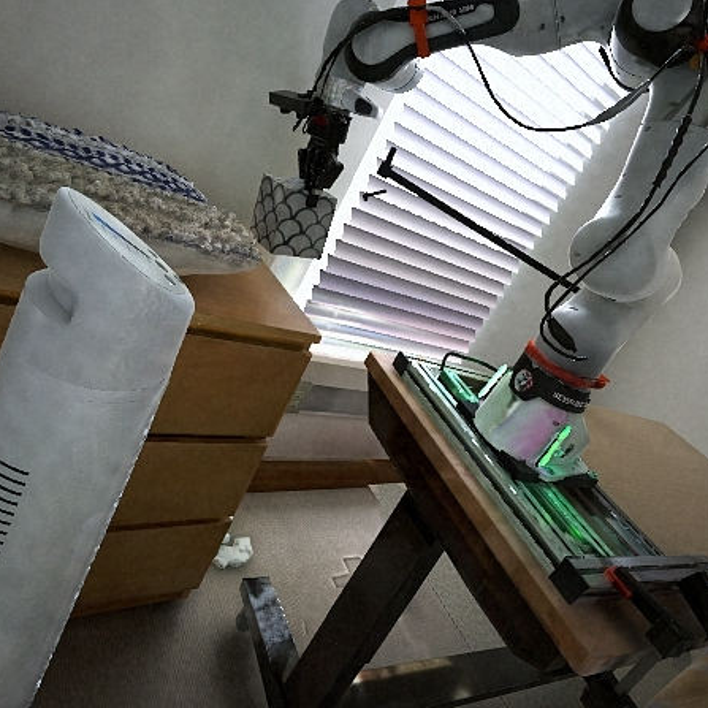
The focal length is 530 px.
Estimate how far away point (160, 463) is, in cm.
97.0
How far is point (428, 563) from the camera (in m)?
0.85
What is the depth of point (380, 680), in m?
1.17
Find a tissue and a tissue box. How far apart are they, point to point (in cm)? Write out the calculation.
Tissue: at (239, 548), depth ~ 141.4 cm
Tissue box: at (281, 201), depth ~ 97.1 cm
Difference in the image plane ~ 86.1 cm
Depth difference = 141.4 - 97.1 = 44.3 cm
Straight-line distance = sqrt(difference in the image plane**2 + depth difference**2) = sqrt(86.1**2 + 44.3**2) = 96.8 cm
